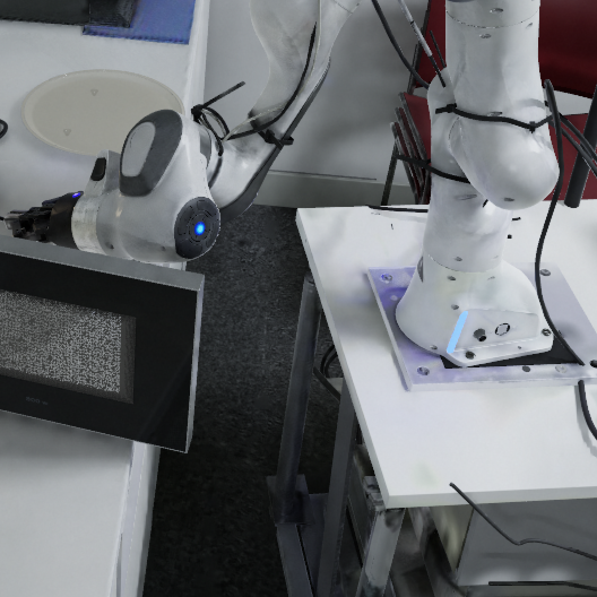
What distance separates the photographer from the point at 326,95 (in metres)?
3.076

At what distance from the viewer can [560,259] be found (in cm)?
197.7

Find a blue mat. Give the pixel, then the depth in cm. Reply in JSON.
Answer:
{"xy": [158, 14], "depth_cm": 217.9}

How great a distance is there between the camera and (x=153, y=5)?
2.205m

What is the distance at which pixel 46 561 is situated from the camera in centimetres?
124.5

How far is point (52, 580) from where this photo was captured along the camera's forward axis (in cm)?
122.9

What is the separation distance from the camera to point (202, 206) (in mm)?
1321

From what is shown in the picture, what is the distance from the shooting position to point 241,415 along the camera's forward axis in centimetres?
268.0

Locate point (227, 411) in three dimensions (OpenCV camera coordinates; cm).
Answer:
(-16.0, 24.6, 268.5)

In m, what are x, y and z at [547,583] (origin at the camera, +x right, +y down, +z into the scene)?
(0.324, 0.374, 1.706)

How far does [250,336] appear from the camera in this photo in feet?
9.440
